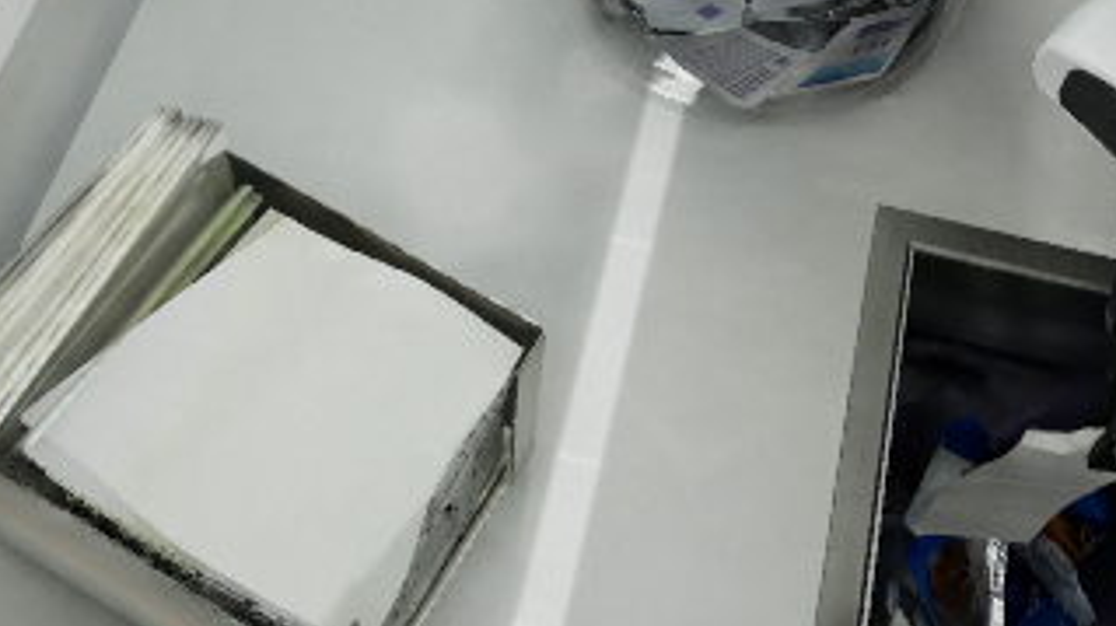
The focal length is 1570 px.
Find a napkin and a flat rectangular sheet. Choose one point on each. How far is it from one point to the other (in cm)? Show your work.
Napkin: at (313, 340), depth ≈ 54.8 cm
Flat rectangular sheet: at (1012, 484), depth ≈ 66.2 cm
Offset across the image ≈ 28.6 cm
Depth offset = 66.2 − 54.8 = 11.4 cm
Straight-line distance = √(offset across the image² + depth offset²) = √(28.6² + 11.4²) = 30.8 cm
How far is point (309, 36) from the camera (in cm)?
75.5
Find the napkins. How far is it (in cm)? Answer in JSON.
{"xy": [110, 281], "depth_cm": 54.5}
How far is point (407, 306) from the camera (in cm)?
55.7
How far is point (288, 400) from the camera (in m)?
0.536
